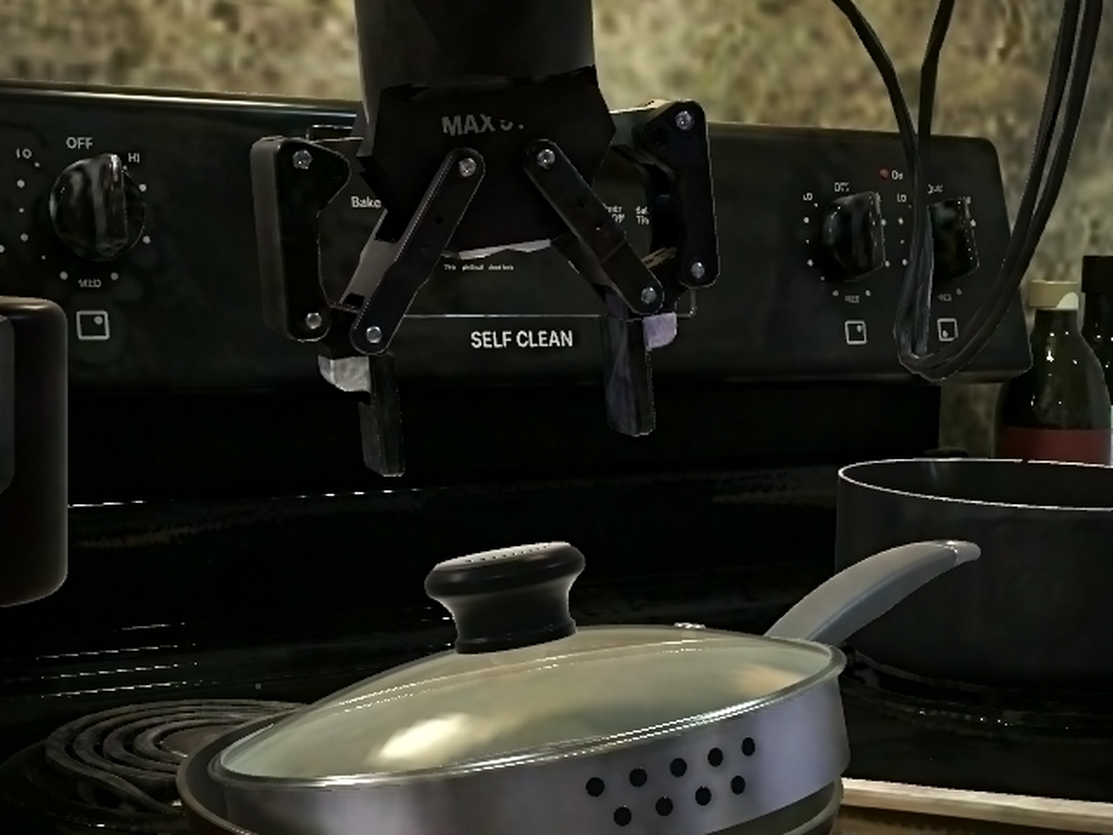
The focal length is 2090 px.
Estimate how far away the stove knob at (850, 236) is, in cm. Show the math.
Actual size ≈ 5.0 cm
Edges: (846, 196), (856, 281)
Size in pixels = √((856 − 846)² + (281 − 196)²) = 86 px
Distance = focal length × actual size / size in pixels = 2090 × 5.0 / 86 = 121.5 cm
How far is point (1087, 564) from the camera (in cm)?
97.7
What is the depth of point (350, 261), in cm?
105.9
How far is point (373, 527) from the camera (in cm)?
111.5
